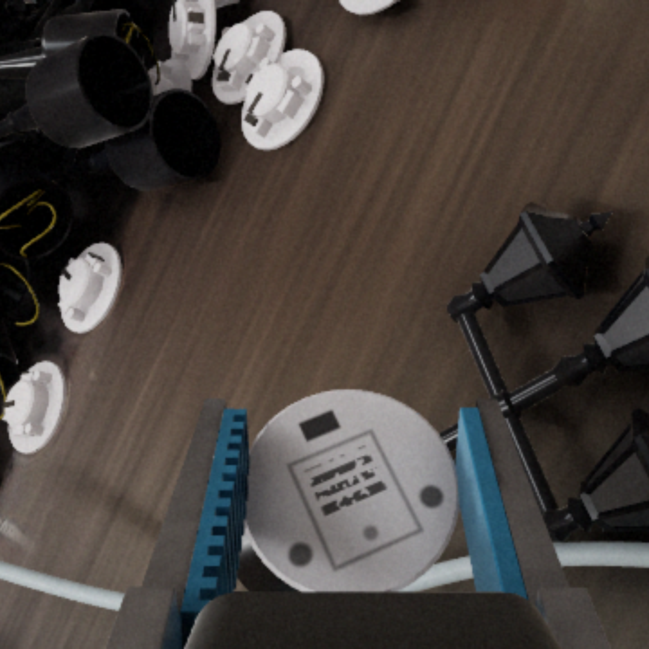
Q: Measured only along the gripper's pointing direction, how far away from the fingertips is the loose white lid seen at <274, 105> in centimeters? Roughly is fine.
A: 18
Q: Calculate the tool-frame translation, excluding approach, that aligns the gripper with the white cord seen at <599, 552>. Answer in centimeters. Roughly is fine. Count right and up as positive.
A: 5, -4
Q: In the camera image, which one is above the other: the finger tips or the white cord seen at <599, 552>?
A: The finger tips
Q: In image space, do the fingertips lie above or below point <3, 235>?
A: Below
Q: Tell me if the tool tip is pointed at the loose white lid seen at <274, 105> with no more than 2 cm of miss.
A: No
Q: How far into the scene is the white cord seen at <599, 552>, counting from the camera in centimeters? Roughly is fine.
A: 18
